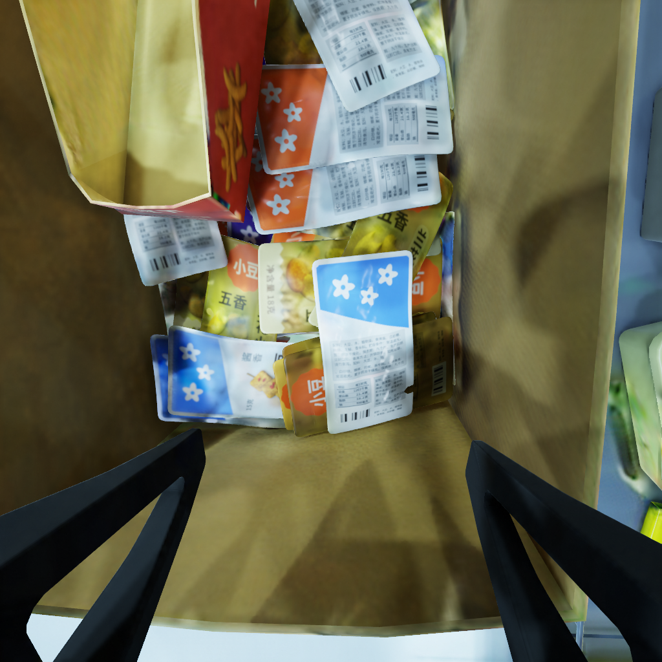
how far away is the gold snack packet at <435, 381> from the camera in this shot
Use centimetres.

26.3cm

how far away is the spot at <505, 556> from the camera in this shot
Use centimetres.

8.9cm

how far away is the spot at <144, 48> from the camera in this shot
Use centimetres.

20.6cm

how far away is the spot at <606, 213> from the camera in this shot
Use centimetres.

9.5cm

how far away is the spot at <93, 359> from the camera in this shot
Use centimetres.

20.9cm

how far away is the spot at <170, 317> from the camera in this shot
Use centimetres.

26.8cm

